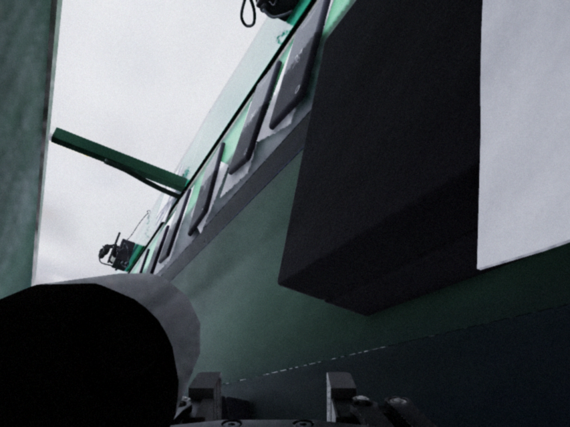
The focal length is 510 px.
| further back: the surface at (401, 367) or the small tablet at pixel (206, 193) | The small tablet at pixel (206, 193). |
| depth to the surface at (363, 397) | 14.2 centimetres. |
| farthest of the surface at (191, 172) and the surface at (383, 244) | The surface at (191, 172). |
